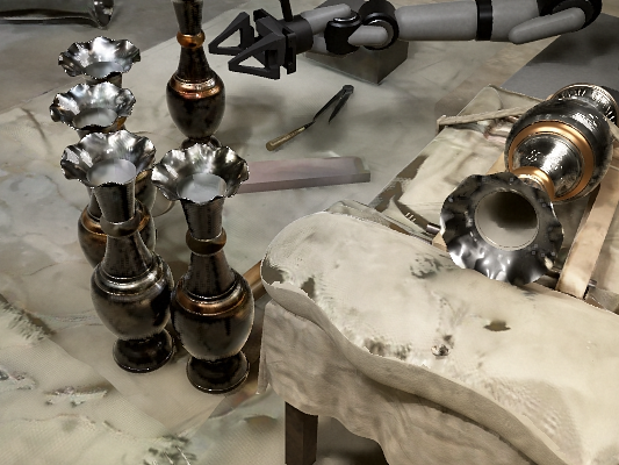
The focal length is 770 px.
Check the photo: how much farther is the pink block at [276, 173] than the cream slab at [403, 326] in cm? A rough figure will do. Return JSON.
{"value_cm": 67}
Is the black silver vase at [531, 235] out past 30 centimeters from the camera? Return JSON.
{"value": true}
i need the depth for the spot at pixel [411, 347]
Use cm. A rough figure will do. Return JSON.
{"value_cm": 57}
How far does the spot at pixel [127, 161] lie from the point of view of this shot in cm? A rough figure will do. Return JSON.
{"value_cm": 82}
